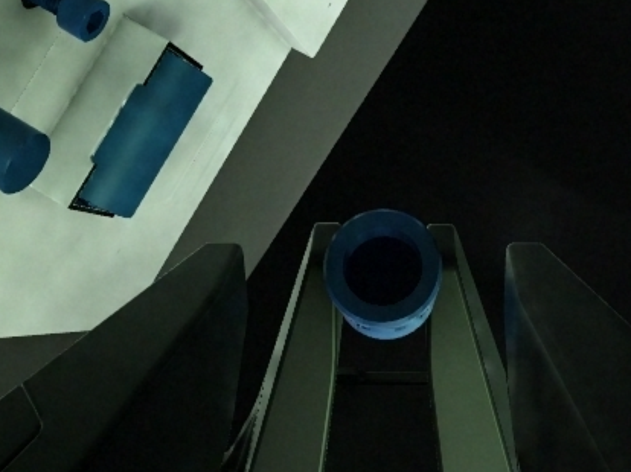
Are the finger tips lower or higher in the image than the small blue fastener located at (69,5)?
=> lower
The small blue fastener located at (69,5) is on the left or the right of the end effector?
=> left
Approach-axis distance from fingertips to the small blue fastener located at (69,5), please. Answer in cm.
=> 15.6 cm
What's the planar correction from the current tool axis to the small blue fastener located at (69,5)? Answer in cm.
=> left: 8.8 cm; down: 1.9 cm
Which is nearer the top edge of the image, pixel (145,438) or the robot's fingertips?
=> the robot's fingertips
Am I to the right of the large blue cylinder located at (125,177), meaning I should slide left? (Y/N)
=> Y
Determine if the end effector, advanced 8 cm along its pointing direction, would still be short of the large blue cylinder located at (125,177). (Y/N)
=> Y
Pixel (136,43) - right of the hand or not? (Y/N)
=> N
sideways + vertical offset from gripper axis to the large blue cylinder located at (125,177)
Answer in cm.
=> left: 9.5 cm; down: 9.7 cm
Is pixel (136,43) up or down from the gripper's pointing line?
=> down
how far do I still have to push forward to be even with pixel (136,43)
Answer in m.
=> 0.222 m
